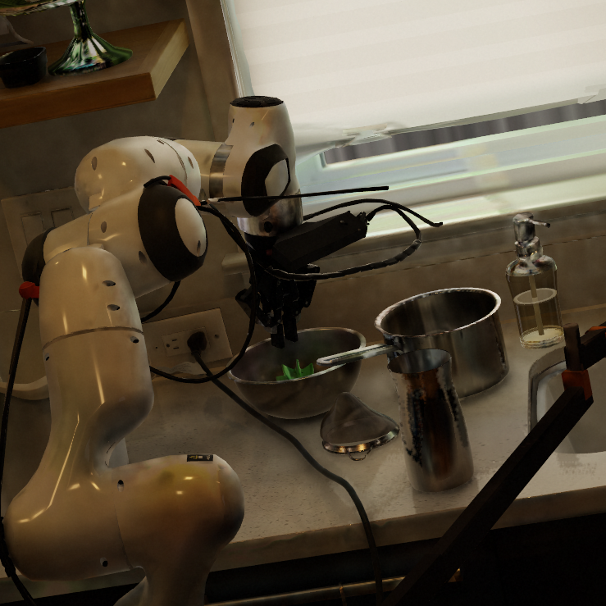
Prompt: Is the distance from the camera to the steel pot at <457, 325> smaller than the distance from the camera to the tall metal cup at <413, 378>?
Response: No

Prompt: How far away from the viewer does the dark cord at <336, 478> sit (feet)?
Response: Approximately 9.6 ft.

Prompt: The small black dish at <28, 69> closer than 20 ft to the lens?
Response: Yes

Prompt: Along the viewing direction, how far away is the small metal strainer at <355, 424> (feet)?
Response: The camera is 10.0 ft from the small metal strainer at <355, 424>.

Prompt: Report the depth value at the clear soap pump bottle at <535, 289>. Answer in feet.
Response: Approximately 10.6 ft.

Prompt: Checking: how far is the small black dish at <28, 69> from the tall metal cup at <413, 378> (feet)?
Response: 2.2 ft

